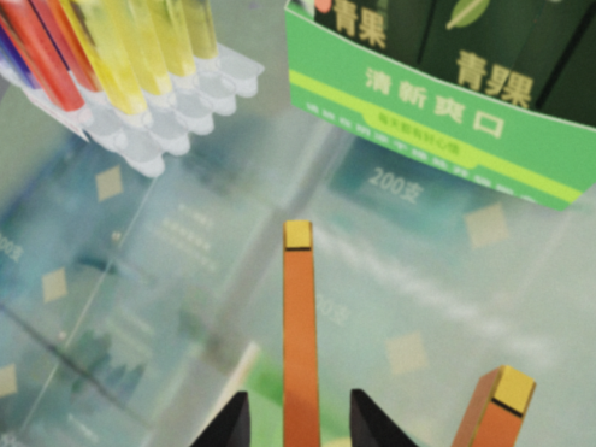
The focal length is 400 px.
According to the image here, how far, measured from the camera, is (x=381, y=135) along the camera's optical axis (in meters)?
0.194

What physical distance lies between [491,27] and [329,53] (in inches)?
2.49

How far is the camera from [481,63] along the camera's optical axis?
0.156m

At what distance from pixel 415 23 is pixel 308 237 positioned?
8.6cm

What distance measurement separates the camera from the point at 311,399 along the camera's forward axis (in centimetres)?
11.5

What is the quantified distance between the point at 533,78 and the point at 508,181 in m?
0.040

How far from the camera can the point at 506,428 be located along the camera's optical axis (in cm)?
11.1

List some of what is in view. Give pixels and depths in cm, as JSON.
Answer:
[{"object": "green display box", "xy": [540, 150], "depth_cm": 15.9}, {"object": "slim orange box", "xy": [304, 316], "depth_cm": 13.1}]

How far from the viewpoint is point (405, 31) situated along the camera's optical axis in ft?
0.524

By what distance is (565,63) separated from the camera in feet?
0.488

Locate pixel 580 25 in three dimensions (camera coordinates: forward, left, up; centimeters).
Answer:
(14.0, -9.1, 6.2)

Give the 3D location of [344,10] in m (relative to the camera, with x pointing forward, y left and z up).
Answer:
(0.166, -0.018, 0.080)

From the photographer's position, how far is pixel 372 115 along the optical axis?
0.189 meters

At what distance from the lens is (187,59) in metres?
0.206
